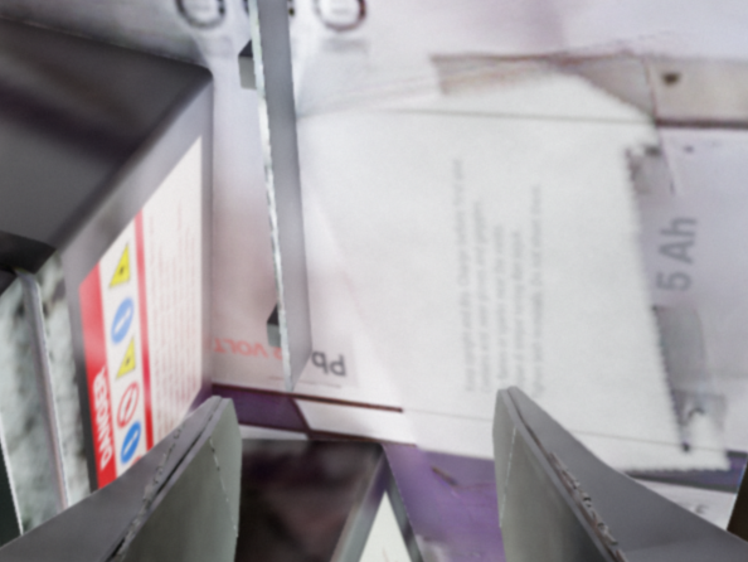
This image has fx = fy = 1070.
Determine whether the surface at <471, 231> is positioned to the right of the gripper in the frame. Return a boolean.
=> True
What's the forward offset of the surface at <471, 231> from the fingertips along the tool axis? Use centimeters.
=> 8.6 cm.
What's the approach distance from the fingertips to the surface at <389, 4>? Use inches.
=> 4.0 in.
